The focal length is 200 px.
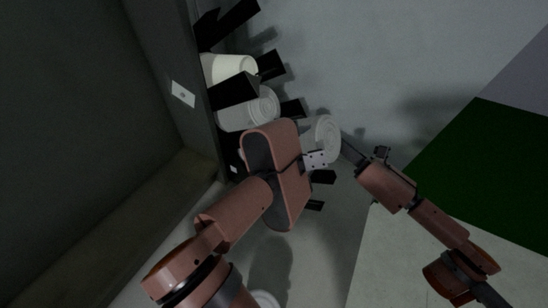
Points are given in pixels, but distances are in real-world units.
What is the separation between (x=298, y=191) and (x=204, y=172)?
1.099ft

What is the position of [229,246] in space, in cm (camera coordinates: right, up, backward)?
(-3.9, -8.1, -17.8)

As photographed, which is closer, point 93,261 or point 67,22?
point 67,22

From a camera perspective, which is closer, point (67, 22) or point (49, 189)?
point (67, 22)

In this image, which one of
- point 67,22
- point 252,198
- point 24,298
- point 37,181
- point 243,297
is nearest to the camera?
point 243,297

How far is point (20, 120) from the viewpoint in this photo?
11.06 inches

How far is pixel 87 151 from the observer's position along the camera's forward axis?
37.2 cm

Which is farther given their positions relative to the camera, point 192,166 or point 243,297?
point 192,166

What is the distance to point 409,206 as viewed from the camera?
37.0 centimetres

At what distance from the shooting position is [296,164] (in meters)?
0.292

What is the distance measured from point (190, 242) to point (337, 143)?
0.351 metres

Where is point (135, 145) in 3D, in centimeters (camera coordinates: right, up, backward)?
(-31.0, 1.9, -45.4)

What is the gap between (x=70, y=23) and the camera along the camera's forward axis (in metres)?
0.287

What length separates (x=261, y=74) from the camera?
41.8cm

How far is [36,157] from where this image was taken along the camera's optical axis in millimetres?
312

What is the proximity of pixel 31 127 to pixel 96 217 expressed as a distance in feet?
0.763

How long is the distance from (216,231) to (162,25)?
330 mm

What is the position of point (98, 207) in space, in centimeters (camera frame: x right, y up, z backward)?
(-37.5, -11.5, -43.5)

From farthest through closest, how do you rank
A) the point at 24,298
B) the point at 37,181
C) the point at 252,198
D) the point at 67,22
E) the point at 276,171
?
the point at 24,298
the point at 37,181
the point at 67,22
the point at 276,171
the point at 252,198

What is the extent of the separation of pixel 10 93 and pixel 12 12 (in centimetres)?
9.7

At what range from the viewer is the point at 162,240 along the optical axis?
0.540 m

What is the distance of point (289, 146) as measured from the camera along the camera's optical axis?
278 millimetres

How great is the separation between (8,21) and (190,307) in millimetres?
381
